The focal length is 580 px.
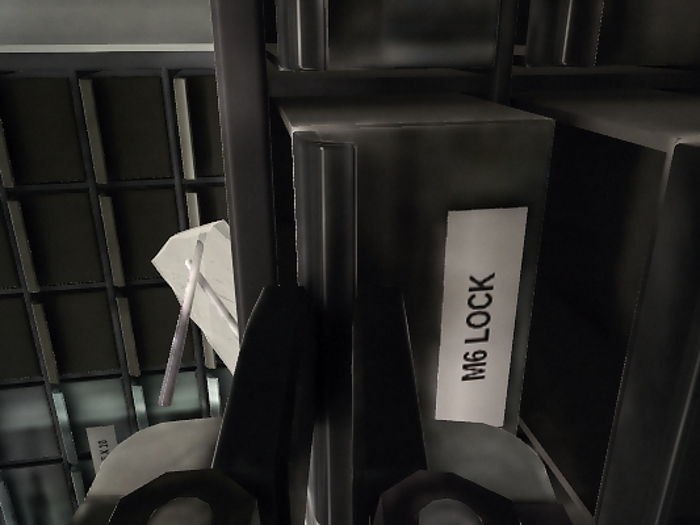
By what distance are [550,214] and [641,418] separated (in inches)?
4.09

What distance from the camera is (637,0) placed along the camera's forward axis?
106 millimetres

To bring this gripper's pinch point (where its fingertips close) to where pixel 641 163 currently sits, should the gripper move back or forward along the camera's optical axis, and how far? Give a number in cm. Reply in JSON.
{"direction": "forward", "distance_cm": 4.5}

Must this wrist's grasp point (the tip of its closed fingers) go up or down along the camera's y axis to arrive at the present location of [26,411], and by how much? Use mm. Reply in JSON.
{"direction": "down", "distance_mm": 79}

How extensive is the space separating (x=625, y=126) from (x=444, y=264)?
0.107ft

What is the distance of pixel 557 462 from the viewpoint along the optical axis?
108mm

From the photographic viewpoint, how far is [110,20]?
1.422 ft

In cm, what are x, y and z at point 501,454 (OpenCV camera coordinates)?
(1.5, 1.9, 5.7)

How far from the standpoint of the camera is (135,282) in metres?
0.340

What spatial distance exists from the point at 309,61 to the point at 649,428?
74 millimetres

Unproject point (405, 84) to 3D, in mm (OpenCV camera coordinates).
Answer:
(10, -33, 107)

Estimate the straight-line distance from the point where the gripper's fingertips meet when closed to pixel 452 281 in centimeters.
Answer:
2.1

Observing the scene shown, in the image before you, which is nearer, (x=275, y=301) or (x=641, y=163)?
(x=275, y=301)

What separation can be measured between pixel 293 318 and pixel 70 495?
15.23 inches

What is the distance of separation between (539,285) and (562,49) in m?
0.099

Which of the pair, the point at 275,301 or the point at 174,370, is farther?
the point at 174,370

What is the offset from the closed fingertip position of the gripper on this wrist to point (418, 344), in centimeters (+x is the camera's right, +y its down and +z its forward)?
(1.4, 0.1, 0.7)

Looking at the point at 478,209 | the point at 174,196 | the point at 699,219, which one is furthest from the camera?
the point at 174,196

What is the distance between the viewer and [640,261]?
137mm

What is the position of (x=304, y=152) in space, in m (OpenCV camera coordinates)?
(-0.006, -0.014, 0.074)

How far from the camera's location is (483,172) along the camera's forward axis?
8.7 centimetres

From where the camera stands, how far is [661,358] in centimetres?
7.7

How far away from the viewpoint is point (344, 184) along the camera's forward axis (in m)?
0.073

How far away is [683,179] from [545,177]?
2.2 cm

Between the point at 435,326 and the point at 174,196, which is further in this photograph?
the point at 174,196

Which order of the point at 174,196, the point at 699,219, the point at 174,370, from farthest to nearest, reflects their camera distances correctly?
1. the point at 174,196
2. the point at 174,370
3. the point at 699,219

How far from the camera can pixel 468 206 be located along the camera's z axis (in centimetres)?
8.9
